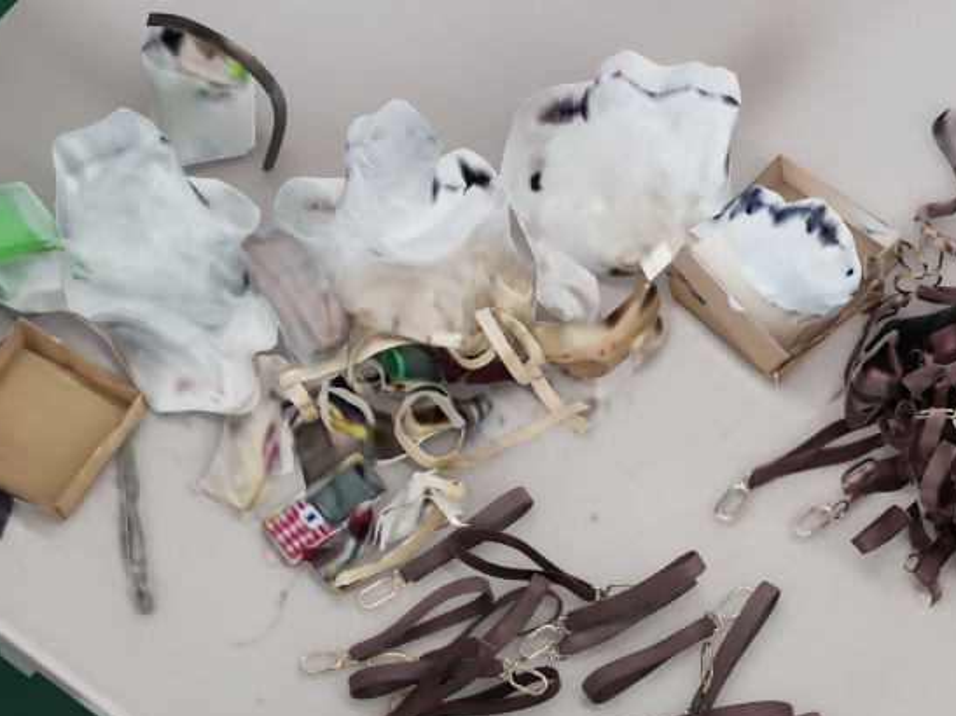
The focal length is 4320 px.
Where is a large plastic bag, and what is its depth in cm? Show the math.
Pixel: (142, 243)
Endpoints: (56, 173), (233, 312)
Size in the image = √((233 − 56)² + (312 − 173)²) = 225 px
Physical size ≈ 23.9 cm
Distance = focal length × physical size / size in the image = 4320 × 23.9 / 225 = 458.9 cm
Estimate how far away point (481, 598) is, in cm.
435.5
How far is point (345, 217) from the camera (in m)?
4.317
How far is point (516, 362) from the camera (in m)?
4.382
